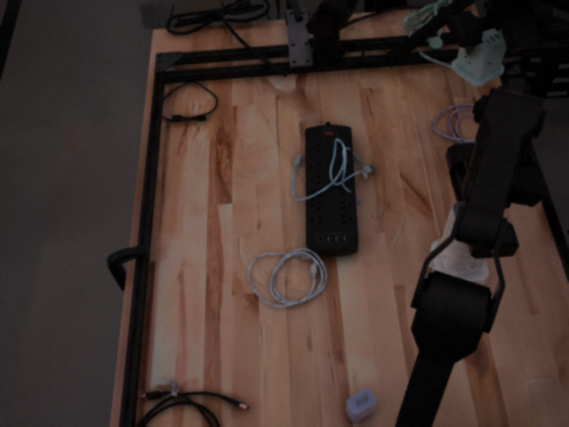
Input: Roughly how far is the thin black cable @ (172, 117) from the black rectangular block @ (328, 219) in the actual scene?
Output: approx. 42 cm
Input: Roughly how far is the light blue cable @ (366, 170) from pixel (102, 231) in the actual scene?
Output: approx. 129 cm
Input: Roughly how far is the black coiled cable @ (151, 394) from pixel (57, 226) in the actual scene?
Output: approx. 139 cm
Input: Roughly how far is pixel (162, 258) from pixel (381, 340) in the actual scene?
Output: approx. 42 cm
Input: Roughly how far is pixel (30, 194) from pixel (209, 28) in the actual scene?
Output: approx. 118 cm
